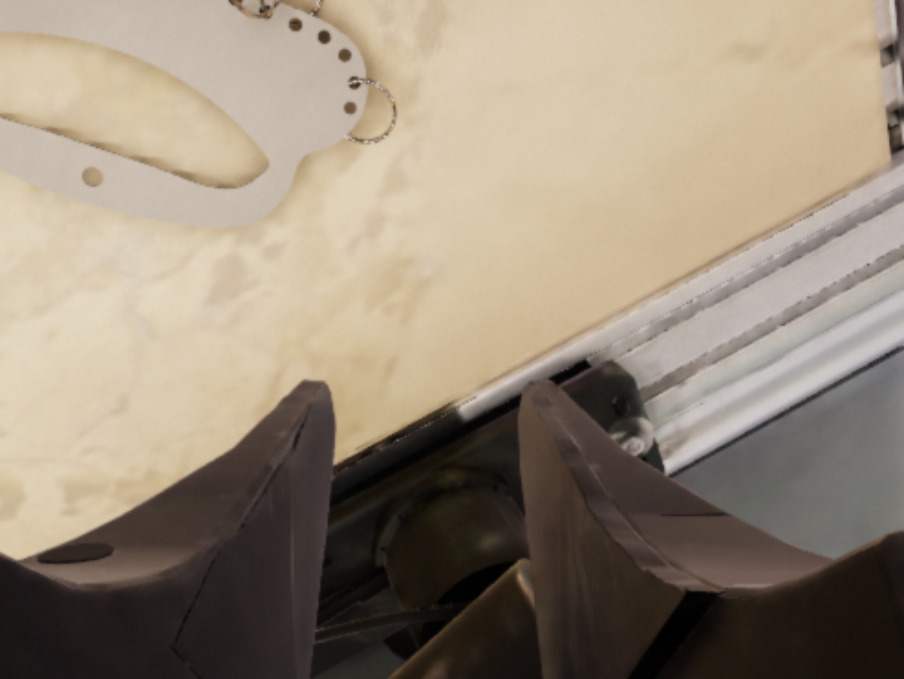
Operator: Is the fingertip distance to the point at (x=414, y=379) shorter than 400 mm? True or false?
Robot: true
